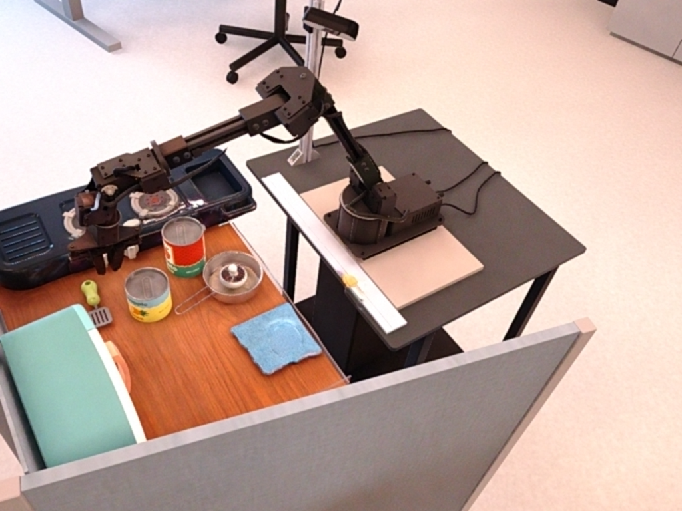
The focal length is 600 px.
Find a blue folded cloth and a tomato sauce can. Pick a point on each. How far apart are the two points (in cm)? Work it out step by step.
Blue folded cloth: pixel (284, 337), depth ≈ 93.4 cm
Tomato sauce can: pixel (188, 241), depth ≈ 96.2 cm
Gap across the image ≈ 21.5 cm
Depth gap = 96.2 - 93.4 = 2.8 cm
Straight-line distance = sqrt(gap across the image^2 + depth gap^2) = sqrt(21.5^2 + 2.8^2) = 21.7 cm
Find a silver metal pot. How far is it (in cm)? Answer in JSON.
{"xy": [236, 257], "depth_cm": 102.6}
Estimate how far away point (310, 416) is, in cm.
66.6
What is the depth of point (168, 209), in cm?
104.5
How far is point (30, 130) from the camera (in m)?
2.347
